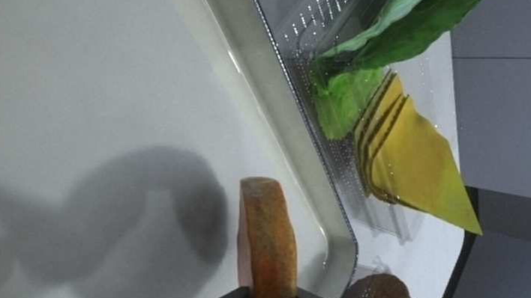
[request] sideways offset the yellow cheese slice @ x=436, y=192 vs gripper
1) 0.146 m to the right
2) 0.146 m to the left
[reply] 1)
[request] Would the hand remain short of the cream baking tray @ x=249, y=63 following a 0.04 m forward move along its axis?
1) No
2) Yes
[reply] 2)
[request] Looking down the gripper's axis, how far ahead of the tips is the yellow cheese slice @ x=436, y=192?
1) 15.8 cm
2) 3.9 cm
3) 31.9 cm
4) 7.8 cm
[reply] 1)
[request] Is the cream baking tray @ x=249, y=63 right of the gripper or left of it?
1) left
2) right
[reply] 1)
